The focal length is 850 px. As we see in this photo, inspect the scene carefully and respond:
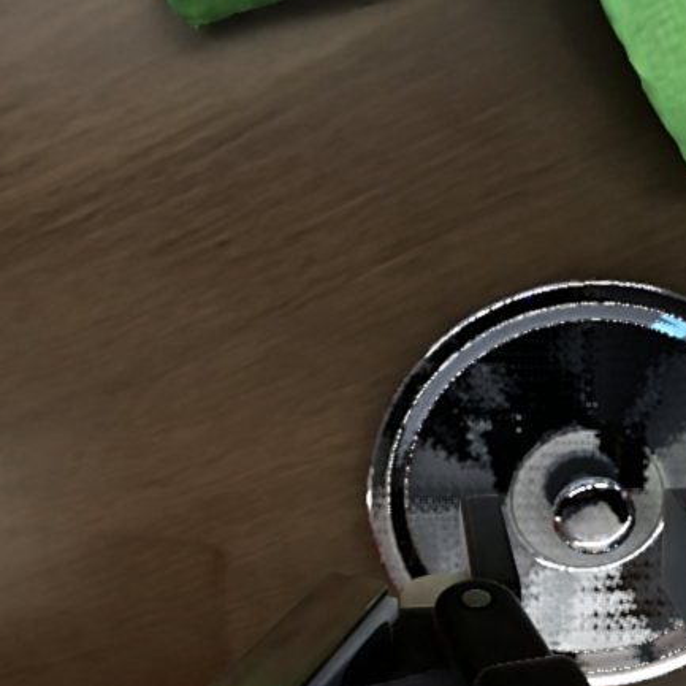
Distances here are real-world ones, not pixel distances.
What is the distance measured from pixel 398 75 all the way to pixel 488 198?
0.100 feet

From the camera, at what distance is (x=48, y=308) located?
0.625 ft

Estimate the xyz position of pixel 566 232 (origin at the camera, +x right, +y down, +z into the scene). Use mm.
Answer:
(46, -23, 175)

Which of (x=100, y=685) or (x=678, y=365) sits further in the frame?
(x=100, y=685)

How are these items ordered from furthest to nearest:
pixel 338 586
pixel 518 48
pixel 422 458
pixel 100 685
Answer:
pixel 100 685 → pixel 422 458 → pixel 518 48 → pixel 338 586

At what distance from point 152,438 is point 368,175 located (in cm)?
7.7

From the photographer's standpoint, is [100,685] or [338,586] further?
[100,685]

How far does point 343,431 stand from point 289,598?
4.5cm

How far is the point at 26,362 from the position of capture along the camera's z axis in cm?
19.4

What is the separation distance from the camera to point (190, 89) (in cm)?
17.6

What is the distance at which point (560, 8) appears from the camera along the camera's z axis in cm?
16.5

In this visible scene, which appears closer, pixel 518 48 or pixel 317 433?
pixel 518 48

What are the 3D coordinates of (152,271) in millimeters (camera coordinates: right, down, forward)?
(-41, -15, 186)

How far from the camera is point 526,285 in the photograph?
0.178 metres

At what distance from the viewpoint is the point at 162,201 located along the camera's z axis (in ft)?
0.598

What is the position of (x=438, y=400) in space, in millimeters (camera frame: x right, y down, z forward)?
(21, 13, 186)

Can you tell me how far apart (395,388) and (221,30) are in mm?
82

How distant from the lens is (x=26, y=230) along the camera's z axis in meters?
0.187

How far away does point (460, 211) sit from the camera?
17.6cm

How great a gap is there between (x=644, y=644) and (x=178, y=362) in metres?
0.126

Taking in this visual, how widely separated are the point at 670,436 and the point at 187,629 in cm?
12.3

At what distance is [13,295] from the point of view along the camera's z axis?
7.51 inches

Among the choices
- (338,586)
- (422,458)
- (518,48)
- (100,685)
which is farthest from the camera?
(100,685)
